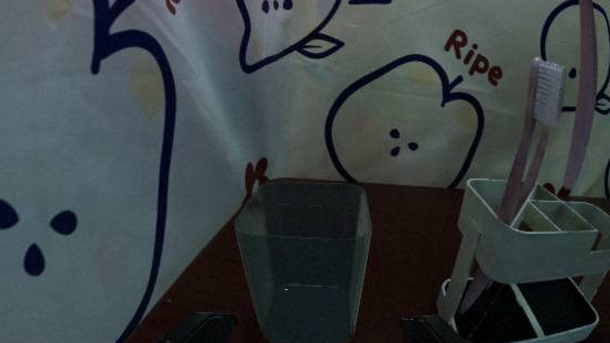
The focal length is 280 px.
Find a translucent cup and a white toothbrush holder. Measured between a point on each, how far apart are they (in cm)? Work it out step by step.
Translucent cup: at (323, 239), depth ~ 13.2 cm
White toothbrush holder: at (547, 298), depth ~ 18.0 cm
Difference across the image ~ 21.9 cm
Depth difference = 18.0 - 13.2 = 4.8 cm
Total distance = sqrt(difference across the image**2 + depth difference**2) = sqrt(21.9**2 + 4.8**2) = 22.4 cm
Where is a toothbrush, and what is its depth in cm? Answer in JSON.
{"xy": [546, 108], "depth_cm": 8.5}
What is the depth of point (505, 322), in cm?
16.7
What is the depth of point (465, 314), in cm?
18.2
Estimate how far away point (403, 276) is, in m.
0.249
